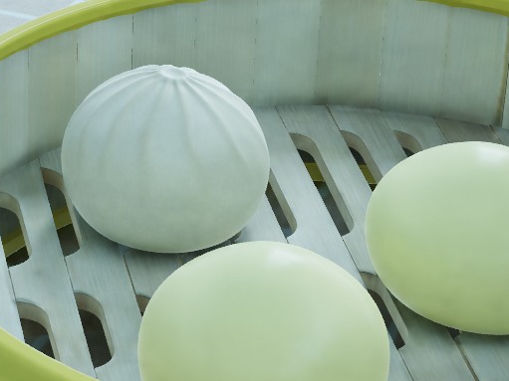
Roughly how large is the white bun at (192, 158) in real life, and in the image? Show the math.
Physical size ≈ 5.1 cm
Opposite edges: (61, 158), (269, 158)
Size in the image = 269 - 61 = 208 px
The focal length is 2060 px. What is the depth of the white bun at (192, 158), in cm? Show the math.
Depth = focal length · physical size / size in the image = 2060 · 5.1 / 208 = 50.5 cm
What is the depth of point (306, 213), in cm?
52.4
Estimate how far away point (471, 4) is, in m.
0.56
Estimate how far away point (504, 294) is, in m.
0.46
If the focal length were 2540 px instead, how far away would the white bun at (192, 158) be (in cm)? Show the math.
Depth = focal length · physical size / size in the image = 2540 · 5.1 / 208 = 62.3 cm
